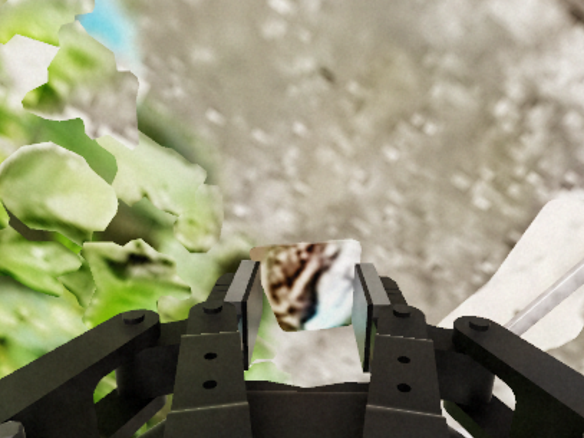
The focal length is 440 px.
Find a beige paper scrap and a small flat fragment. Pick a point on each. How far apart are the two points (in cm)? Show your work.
Beige paper scrap: at (548, 239), depth: about 18.2 cm
Small flat fragment: at (293, 295), depth: about 15.3 cm
Offset across the image: about 10.7 cm
Depth offset = 18.2 - 15.3 = 2.9 cm
Distance = sqrt(offset across the image^2 + depth offset^2) = sqrt(10.7^2 + 2.9^2) = 11.1 cm
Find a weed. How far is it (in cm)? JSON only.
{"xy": [72, 200], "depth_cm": 15.2}
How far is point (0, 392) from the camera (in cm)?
8.0
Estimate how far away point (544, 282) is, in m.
0.186
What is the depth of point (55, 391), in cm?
8.1
